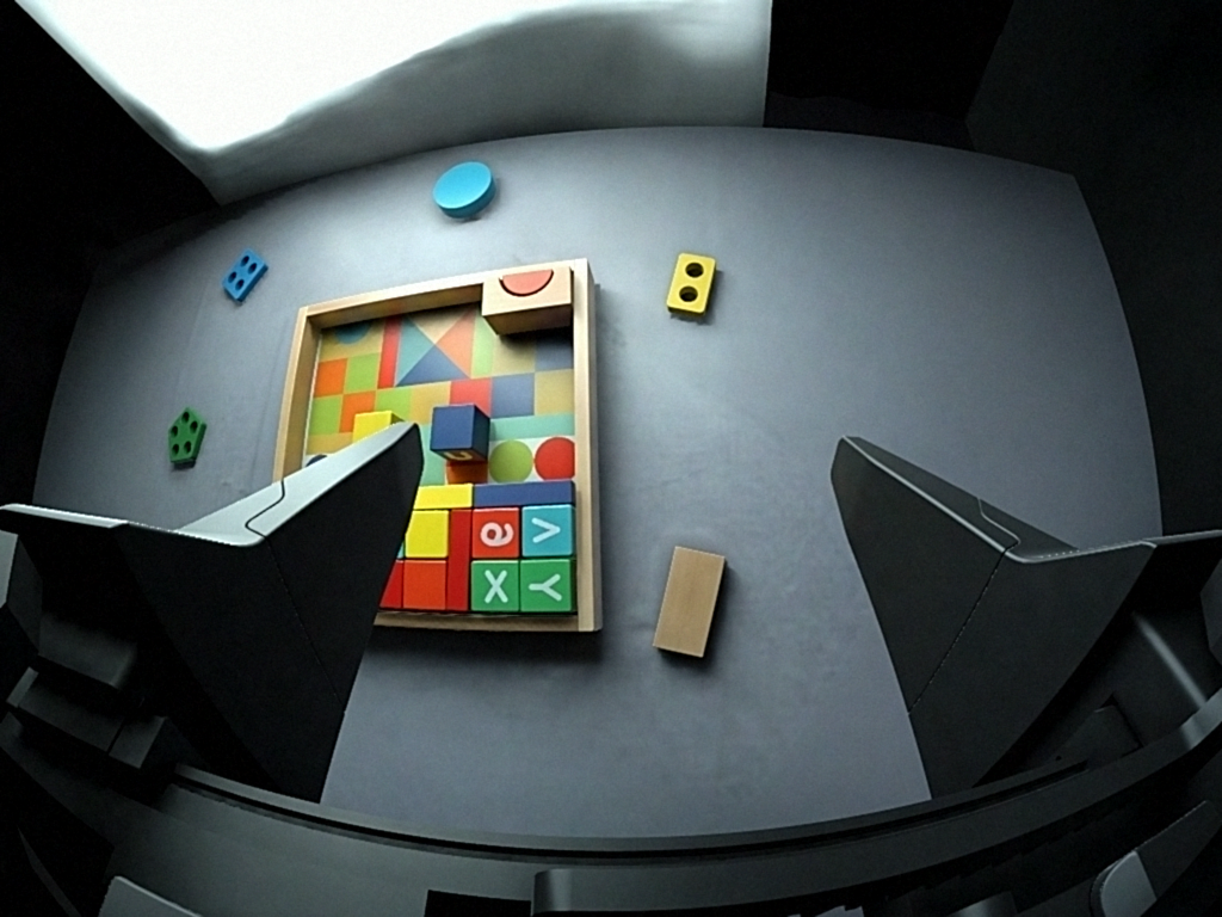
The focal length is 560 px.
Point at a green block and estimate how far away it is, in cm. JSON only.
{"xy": [498, 596], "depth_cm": 30.1}
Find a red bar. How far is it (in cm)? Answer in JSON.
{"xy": [461, 558], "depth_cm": 30.9}
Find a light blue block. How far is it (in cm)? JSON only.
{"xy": [557, 522], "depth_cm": 30.6}
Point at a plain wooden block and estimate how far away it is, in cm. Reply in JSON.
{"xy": [689, 609], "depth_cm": 30.5}
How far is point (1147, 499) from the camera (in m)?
0.281
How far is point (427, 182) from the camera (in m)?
0.431
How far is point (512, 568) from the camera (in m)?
0.303
